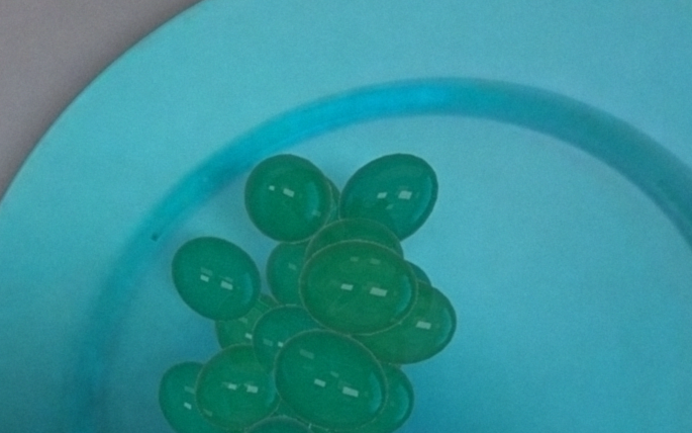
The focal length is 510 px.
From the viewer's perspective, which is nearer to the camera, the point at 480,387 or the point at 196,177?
the point at 196,177

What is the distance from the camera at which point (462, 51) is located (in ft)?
0.417

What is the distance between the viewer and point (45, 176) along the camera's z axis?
0.353 ft

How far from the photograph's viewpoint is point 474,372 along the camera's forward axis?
0.465 ft

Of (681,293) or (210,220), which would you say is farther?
(681,293)

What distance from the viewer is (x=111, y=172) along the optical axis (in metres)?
0.112

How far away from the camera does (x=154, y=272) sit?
12.3 centimetres

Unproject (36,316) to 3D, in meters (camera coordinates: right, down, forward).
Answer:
(-0.076, 0.024, 0.110)

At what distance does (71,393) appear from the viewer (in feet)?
0.376

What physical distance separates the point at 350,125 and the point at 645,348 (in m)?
0.098

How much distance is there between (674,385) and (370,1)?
0.128m

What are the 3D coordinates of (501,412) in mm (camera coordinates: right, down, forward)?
(39, 53, 144)

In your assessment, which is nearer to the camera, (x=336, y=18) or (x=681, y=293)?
(x=336, y=18)

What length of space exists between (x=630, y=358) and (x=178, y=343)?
0.119 metres

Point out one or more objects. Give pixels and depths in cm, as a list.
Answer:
- green grapes [356,329]: 8.5 cm

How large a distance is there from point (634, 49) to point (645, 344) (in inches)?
2.93

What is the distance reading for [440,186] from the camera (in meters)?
0.136

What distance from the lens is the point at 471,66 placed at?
5.05 inches
